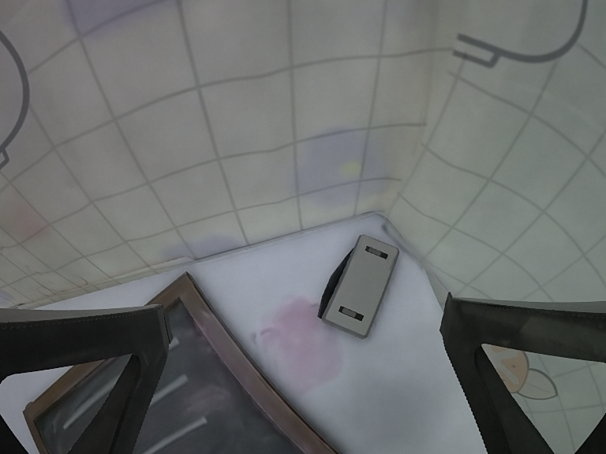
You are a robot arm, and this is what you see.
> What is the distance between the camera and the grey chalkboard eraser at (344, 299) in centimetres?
27.4 cm
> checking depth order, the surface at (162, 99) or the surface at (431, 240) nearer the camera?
The surface at (162, 99)
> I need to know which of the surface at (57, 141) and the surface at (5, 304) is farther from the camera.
The surface at (5, 304)
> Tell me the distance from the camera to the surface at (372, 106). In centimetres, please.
21.3 cm
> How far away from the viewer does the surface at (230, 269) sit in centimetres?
31.9 cm
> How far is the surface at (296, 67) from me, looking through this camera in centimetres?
16.9 cm
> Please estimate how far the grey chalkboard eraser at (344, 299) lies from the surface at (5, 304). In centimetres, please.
60.3 cm
